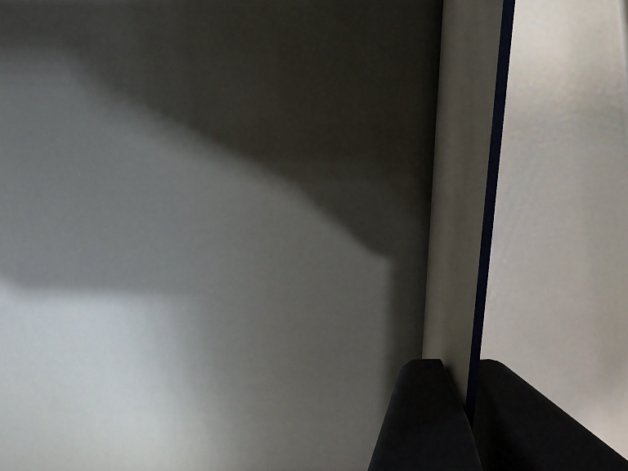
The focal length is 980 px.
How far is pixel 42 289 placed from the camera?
10.6cm

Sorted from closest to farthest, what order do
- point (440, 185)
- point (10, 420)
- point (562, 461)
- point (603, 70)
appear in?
point (562, 461), point (440, 185), point (10, 420), point (603, 70)

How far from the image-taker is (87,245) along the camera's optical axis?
0.103 meters

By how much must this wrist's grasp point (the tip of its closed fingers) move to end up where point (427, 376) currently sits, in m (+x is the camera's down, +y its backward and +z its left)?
(-0.005, 0.011, 0.003)

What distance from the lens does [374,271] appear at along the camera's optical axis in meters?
0.104

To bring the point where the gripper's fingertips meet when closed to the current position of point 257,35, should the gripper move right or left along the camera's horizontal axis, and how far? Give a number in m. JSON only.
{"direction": "left", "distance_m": 0.017}

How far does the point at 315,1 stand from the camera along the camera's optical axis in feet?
0.294

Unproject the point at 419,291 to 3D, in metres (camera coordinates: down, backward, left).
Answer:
(0.006, -0.105, -0.011)

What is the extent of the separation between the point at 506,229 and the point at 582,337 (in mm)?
45

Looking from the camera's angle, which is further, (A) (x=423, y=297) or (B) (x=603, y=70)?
(B) (x=603, y=70)

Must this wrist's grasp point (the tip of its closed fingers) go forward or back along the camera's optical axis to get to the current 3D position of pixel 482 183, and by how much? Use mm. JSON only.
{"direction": "back", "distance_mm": 25}

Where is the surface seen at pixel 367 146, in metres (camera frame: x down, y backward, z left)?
(-0.009, -0.097, -0.005)

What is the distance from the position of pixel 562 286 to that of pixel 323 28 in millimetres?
206

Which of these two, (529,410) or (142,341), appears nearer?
(529,410)

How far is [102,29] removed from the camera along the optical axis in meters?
0.091

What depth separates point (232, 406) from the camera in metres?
0.113

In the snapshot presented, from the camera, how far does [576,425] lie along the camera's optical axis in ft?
0.220

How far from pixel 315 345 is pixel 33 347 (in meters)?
0.031

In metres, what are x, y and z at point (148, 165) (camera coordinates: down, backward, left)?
(-0.007, -0.098, 0.017)

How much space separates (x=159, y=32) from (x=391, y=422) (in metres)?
0.044

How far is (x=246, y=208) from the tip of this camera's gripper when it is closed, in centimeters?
2.9

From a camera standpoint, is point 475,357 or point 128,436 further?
point 128,436

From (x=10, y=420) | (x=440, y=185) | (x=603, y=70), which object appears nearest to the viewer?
(x=440, y=185)

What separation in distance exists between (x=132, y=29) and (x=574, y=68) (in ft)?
0.592

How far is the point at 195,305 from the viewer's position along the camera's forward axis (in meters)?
0.106

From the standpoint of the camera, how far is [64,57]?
0.093 metres
